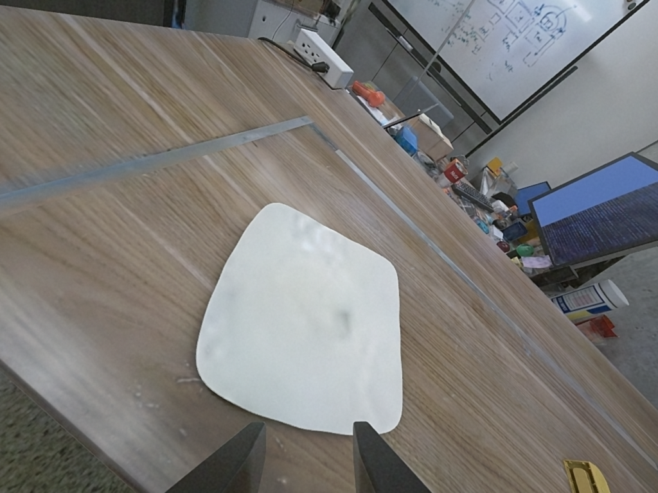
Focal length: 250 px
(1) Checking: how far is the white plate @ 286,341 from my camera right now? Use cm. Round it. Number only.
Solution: 23
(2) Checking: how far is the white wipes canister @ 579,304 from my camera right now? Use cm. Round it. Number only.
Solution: 95
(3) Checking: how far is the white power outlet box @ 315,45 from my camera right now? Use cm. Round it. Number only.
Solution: 58
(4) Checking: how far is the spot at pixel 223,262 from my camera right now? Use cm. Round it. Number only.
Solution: 24
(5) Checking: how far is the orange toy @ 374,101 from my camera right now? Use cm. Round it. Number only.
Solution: 107
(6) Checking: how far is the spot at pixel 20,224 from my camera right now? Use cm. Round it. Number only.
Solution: 18
